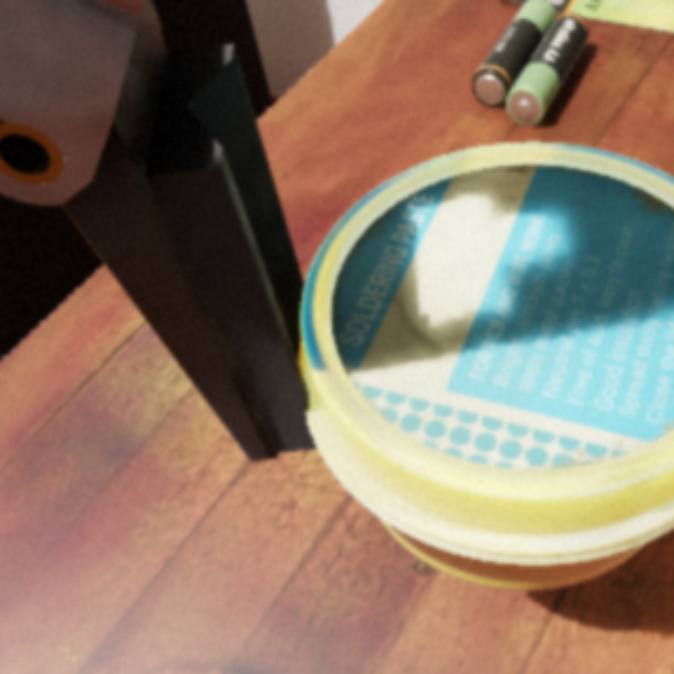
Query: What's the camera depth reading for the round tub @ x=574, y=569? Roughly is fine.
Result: 10 cm.
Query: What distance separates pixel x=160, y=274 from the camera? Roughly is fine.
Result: 9 cm.
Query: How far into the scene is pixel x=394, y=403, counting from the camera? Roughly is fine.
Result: 9 cm.
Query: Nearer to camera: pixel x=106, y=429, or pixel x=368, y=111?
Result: Pixel x=106, y=429.
